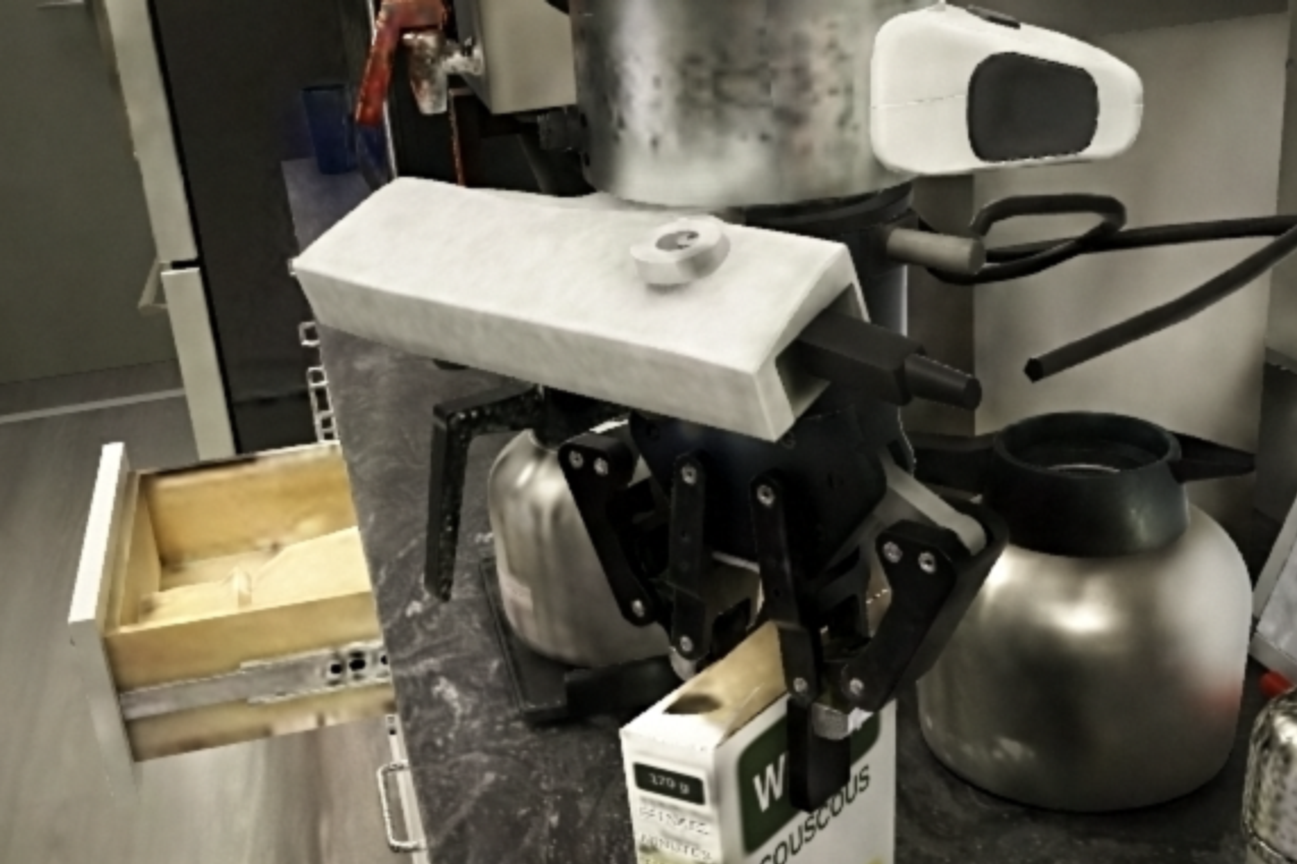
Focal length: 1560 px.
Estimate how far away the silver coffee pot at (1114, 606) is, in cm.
78.6
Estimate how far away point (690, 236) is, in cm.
30.6
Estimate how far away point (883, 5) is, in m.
0.336
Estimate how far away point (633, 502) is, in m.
0.472
